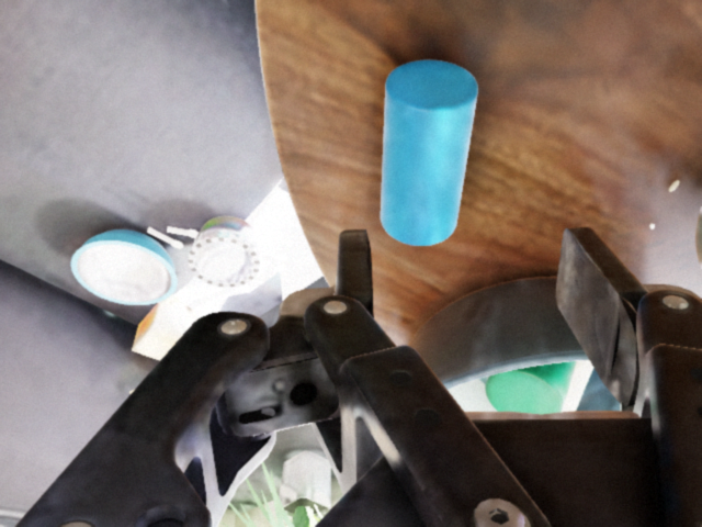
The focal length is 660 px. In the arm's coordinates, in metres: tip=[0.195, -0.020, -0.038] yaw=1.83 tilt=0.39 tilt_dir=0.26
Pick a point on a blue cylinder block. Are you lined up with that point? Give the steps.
Blue cylinder block: at (417, 133)
Where the gripper would land: (441, 136)
Error right in the picture ≈ -0.008 m
Error up in the picture ≈ 0.001 m
Picture right, in the arm's axes = (cos(yaw), sin(yaw)) = (cos(1.83), sin(1.83)) = (-0.256, 0.967)
Picture up, in the arm's axes = (-sin(yaw), cos(yaw)) = (-0.967, -0.256)
Move = error right × picture right + error up × picture up = -0.008 × (-0.256, 0.967) + 0.001 × (-0.967, -0.256) = (0.001, -0.008) m
Goal = tip + move = (0.195, -0.020) + (0.001, -0.008) = (0.196, -0.028) m
Distance to move = √(0.001² + (-0.008)²) = 0.008 m
Lined up (within 0.02 m)? 0.008 < 0.02, so yes
